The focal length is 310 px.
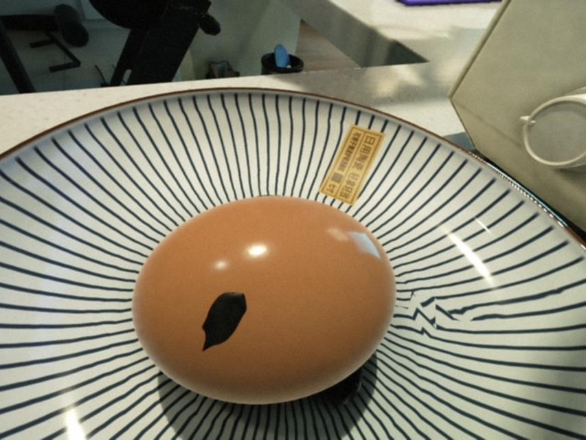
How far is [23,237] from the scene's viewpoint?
0.283 feet

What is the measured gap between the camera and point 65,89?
1674mm

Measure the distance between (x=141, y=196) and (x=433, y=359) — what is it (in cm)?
10.8

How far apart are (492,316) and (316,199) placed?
7.0 centimetres

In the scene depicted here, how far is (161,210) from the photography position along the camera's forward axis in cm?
11.1

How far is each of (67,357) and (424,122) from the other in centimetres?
20.9

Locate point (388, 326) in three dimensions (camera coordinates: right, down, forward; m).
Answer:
(0.019, 0.022, 0.065)

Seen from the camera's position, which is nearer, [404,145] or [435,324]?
[435,324]

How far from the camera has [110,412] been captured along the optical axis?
7.1 cm

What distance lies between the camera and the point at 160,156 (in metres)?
0.120

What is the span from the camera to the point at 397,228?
0.403ft

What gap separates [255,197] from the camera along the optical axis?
67 mm

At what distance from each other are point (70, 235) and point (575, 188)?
0.185 m

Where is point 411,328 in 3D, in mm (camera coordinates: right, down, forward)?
(36, 33, 97)

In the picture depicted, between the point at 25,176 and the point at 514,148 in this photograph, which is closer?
the point at 25,176

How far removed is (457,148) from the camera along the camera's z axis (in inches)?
4.87
